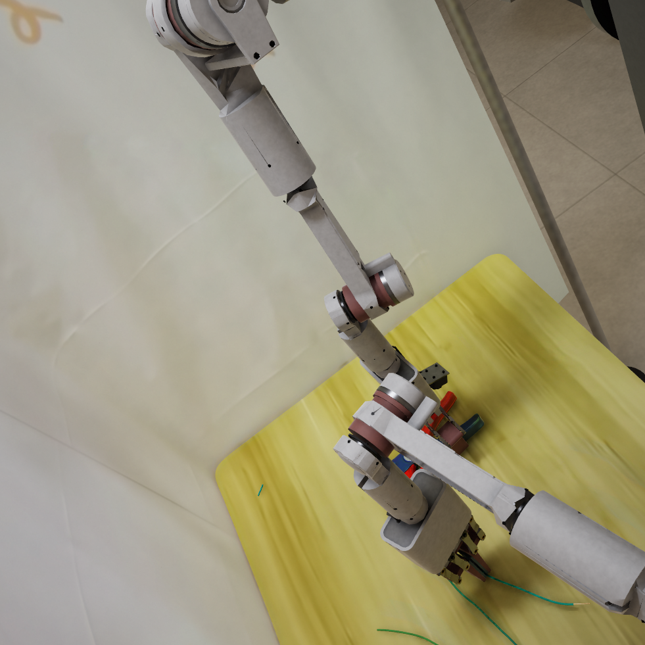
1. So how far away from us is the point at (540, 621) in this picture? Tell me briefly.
The point at (540, 621) sits about 87.0 cm away.
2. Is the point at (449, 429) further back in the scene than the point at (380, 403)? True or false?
true
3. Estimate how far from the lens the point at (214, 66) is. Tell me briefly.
66.9 cm, roughly.
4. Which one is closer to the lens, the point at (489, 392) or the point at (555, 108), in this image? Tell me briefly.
Closer: the point at (489, 392)
